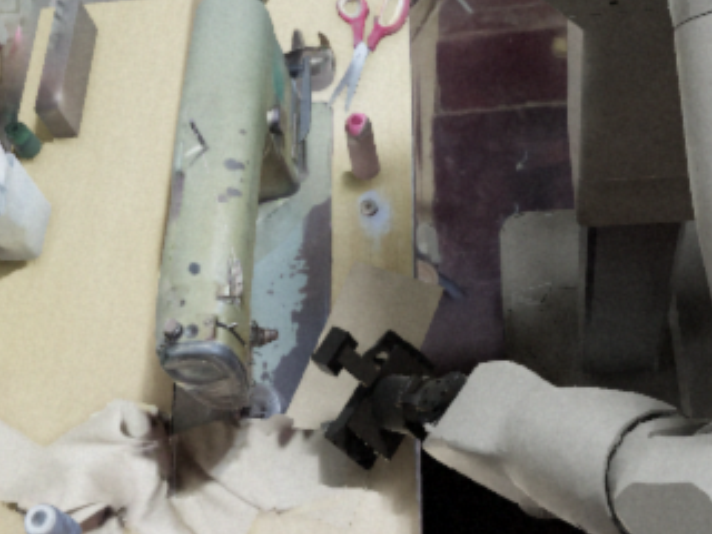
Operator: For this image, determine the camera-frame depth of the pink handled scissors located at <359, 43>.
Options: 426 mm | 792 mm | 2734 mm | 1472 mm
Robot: 1472 mm
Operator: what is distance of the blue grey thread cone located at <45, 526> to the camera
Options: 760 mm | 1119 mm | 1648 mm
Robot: 1119 mm
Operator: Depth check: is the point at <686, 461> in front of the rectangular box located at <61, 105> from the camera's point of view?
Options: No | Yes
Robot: Yes
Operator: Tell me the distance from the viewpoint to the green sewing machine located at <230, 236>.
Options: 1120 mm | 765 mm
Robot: 1120 mm
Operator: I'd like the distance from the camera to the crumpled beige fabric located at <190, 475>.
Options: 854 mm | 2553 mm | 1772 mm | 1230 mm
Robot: 1230 mm
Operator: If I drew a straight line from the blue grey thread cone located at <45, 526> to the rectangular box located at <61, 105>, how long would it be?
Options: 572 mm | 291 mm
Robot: 572 mm
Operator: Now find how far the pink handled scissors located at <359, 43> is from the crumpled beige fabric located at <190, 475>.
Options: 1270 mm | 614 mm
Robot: 614 mm
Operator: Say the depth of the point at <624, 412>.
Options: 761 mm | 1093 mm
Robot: 761 mm
